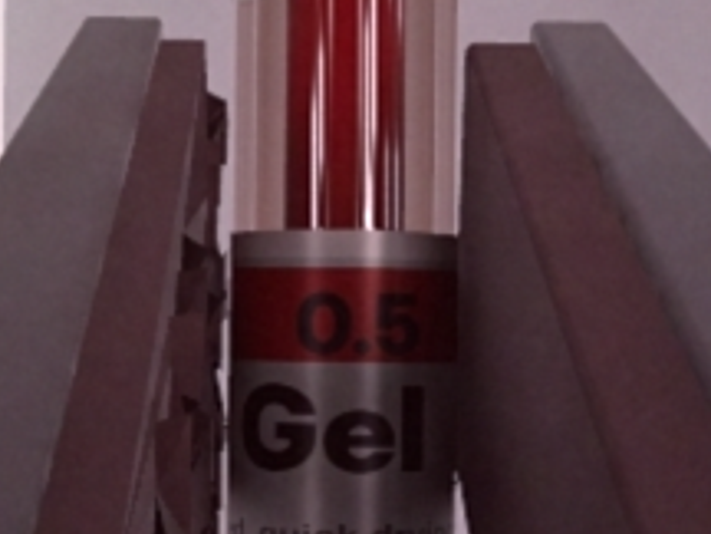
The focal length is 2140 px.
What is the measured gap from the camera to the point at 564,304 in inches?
2.44

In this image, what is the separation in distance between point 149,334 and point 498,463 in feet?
0.074

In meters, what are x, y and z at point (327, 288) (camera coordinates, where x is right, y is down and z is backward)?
(-0.001, 0.001, -0.090)

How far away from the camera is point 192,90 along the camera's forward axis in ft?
0.278

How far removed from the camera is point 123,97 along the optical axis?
0.081m

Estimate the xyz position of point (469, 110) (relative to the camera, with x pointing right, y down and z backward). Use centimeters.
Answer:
(0.5, -0.7, -9.2)

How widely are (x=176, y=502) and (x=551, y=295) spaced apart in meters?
0.013

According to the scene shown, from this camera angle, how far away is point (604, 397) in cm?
5.5

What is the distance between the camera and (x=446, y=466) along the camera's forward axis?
0.093 meters

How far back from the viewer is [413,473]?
0.299 ft

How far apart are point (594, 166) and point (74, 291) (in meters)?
0.023

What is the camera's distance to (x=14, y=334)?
57 mm

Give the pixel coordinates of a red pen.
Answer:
(337, 420)

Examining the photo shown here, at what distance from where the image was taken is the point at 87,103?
80 millimetres
